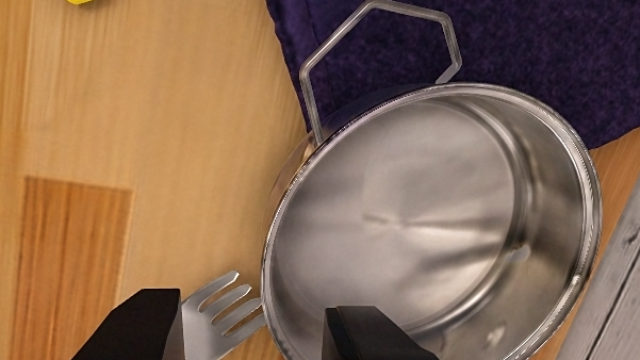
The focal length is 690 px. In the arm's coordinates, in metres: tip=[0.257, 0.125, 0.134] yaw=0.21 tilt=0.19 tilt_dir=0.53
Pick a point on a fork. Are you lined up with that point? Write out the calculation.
Fork: pixel (212, 344)
Where the gripper would land: (204, 209)
Gap right in the picture ≈ 0.002 m
Gap up in the picture ≈ -0.048 m
Picture right, in the arm's axes = (cos(yaw), sin(yaw)) = (cos(0.21), sin(0.21)) = (0.978, 0.208)
Picture up, in the arm's axes = (-sin(yaw), cos(yaw)) = (-0.208, 0.978)
Move = gap right × picture right + gap up × picture up = 0.002 × (0.978, 0.208) + (-0.048) × (-0.208, 0.978) = (0.012, -0.047) m
New position = tip + move = (0.257, 0.125) + (0.012, -0.047) = (0.269, 0.078) m
Distance to move = √(0.012² + (-0.047)²) = 0.049 m
Lined up (within 0.02 m)? 0.049 ≥ 0.02, so no
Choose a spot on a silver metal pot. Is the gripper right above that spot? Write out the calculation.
Silver metal pot: pixel (408, 181)
Where the gripper would land: (204, 209)
Gap right in the picture ≈ 0.064 m
Gap up in the picture ≈ 0.008 m
Picture right, in the arm's axes = (cos(yaw), sin(yaw)) = (cos(0.21), sin(0.21)) = (0.978, 0.208)
Picture up, in the arm's axes = (-sin(yaw), cos(yaw)) = (-0.208, 0.978)
Move = gap right × picture right + gap up × picture up = 0.064 × (0.978, 0.208) + 0.008 × (-0.208, 0.978) = (0.061, 0.021) m
New position = tip + move = (0.257, 0.125) + (0.061, 0.021) = (0.318, 0.146) m
Distance to move = √(0.061² + 0.021²) = 0.065 m
Lined up (within 0.02 m)? 0.065 ≥ 0.02, so no
